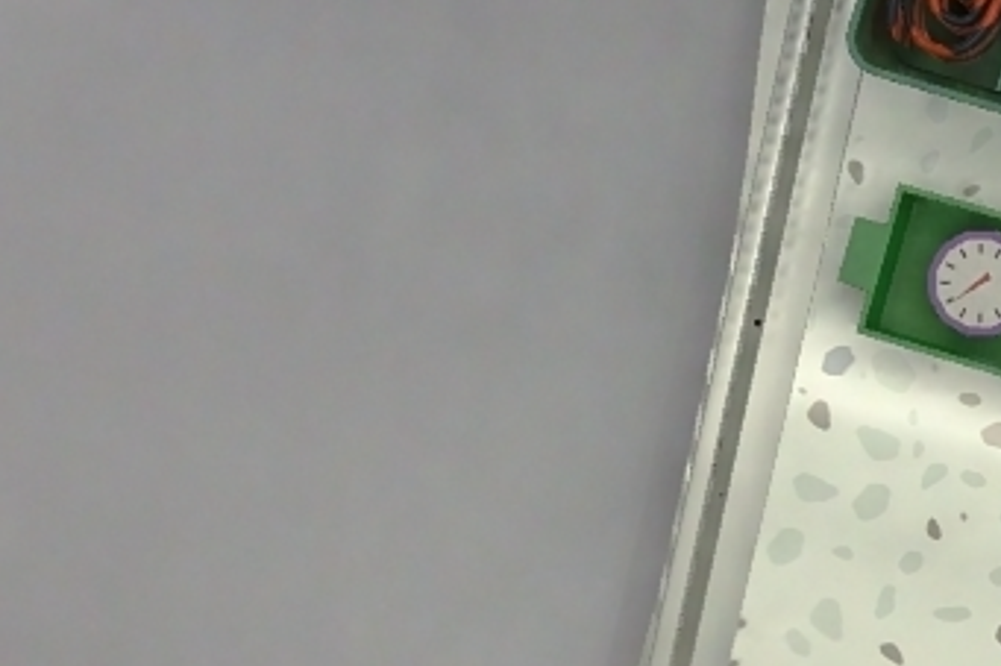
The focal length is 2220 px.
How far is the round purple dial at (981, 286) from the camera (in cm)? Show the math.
True size ≈ 4.6 cm
Opposite edges: (981, 231), (981, 336)
Size in the image = 336 − 231 = 105 px
Depth = focal length × true size ÷ size in the image = 2220 × 4.6 ÷ 105 = 97.3 cm
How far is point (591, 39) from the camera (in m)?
0.807
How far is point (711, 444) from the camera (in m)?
1.041
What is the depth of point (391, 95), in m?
0.640
